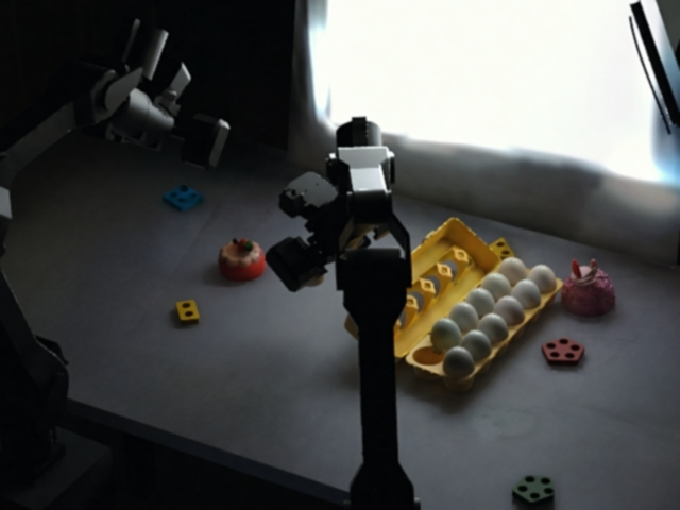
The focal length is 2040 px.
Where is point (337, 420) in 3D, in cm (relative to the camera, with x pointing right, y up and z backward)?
(-0.3, -20.6, -253.8)

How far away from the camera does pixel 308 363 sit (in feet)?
8.65

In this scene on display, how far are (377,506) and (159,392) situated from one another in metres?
0.49

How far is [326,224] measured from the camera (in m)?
2.54

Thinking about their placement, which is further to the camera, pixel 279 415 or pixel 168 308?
pixel 168 308

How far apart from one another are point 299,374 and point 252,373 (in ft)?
0.20

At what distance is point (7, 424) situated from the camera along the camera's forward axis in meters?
2.44

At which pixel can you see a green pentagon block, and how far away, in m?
(531, 489), 2.406 m

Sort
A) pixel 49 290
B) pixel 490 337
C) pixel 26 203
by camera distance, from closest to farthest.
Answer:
1. pixel 490 337
2. pixel 49 290
3. pixel 26 203

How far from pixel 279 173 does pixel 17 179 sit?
1.281 ft

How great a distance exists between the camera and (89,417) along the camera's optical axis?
258.4 centimetres

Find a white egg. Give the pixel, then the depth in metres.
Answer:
[456, 360], 2.554 metres

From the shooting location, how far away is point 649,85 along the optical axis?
2574 mm

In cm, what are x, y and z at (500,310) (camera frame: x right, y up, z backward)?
(20.9, -7.2, -264.8)

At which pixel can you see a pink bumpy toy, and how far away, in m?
(581,295), 2.703 m

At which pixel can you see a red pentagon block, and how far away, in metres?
(573, 351), 2.633 metres

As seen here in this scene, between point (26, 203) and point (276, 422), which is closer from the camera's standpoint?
point (276, 422)

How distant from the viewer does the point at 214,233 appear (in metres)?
2.90

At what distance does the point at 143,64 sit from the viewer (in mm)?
2415

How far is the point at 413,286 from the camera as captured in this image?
2.70m

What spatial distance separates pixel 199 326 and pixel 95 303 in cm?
15.5
